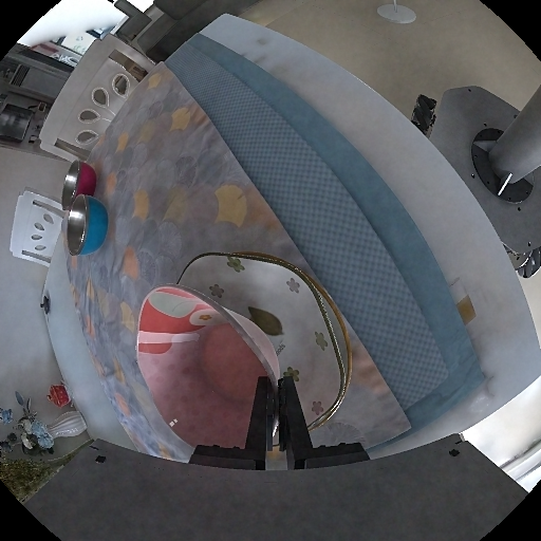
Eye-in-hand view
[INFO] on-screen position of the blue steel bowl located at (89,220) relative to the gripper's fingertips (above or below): above
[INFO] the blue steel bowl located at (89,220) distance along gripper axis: 0.178 m
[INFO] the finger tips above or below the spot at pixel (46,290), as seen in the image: below
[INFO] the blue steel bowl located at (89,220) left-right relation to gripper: left
